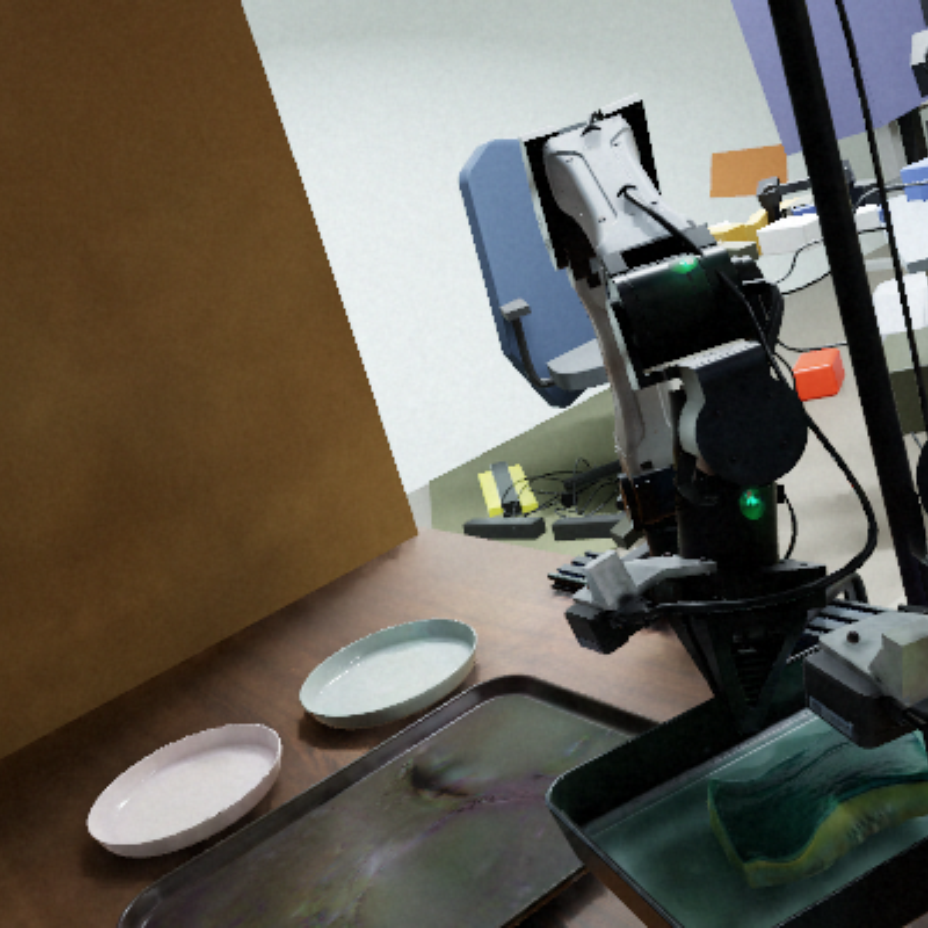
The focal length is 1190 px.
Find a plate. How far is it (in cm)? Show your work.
Location: (395, 667)
Endpoints: (304, 709), (477, 639)
Span in pixels = √((477 - 304)² + (709 - 639)²) = 187 px
Real span ≈ 18.4 cm
Depth = focal length · real span / span in pixels = 1190 · 18.4 / 187 = 117.1 cm
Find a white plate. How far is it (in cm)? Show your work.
Location: (177, 794)
Endpoints: (93, 839), (280, 745)
Span in pixels = √((280 - 93)² + (839 - 745)²) = 209 px
Real span ≈ 18.3 cm
Depth = focal length · real span / span in pixels = 1190 · 18.3 / 209 = 104.2 cm
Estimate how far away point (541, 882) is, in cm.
80.5
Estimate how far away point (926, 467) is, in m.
0.451
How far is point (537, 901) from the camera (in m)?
0.766
